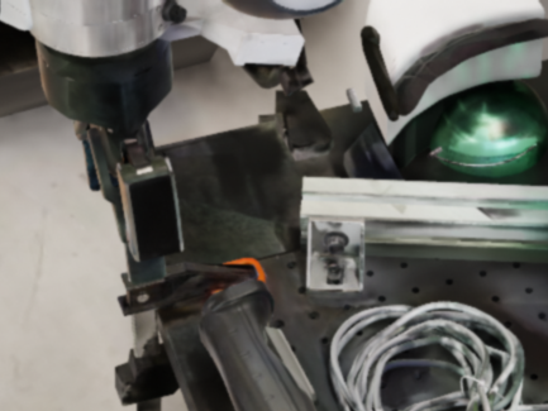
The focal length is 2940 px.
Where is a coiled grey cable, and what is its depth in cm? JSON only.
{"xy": [457, 326], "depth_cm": 202.4}
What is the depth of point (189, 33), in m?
1.635
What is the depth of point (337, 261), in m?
2.103
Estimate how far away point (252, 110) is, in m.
3.224
